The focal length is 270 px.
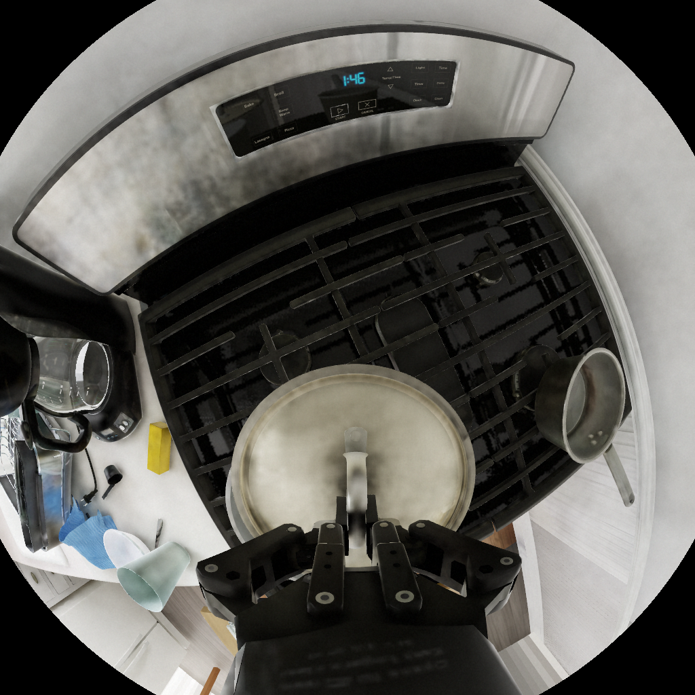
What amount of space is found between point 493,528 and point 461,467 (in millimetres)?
238

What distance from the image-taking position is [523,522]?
3.505 feet

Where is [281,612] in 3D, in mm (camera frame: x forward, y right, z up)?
(57, -22, -86)

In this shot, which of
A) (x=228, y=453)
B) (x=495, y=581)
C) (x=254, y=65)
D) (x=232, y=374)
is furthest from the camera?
(x=228, y=453)

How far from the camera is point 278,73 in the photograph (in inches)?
5.55

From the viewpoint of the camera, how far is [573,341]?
15.24 inches

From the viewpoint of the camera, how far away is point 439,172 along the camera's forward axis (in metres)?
0.376

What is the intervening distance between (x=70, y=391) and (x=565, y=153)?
3.139 ft

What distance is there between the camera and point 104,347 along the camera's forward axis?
32.9cm

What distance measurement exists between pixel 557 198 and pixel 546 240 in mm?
182

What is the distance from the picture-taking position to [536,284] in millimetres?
409

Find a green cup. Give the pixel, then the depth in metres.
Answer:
(157, 581), 0.219 metres

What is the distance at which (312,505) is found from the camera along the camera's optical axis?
178 millimetres

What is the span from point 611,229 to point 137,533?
109.7 centimetres

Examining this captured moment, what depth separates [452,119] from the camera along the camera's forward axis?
0.241m

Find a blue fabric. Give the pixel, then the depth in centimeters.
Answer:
(106, 522), 31.8 centimeters

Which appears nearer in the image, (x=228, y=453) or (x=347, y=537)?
(x=347, y=537)

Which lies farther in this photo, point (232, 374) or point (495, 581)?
point (232, 374)

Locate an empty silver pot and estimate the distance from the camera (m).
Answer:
(581,404), 0.317 m

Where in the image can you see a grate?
(246,259)

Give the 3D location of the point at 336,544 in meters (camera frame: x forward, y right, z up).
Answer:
(0.094, -0.004, -0.083)
